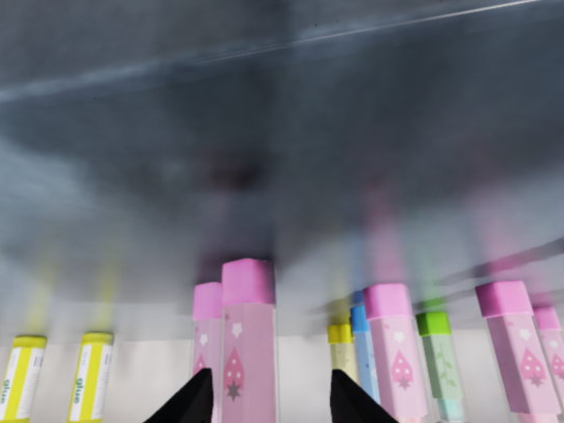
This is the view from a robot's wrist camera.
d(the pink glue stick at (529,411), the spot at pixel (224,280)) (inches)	5.7
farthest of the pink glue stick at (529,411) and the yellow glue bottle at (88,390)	yellow glue bottle
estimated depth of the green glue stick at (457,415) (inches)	8.8
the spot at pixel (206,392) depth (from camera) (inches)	3.7
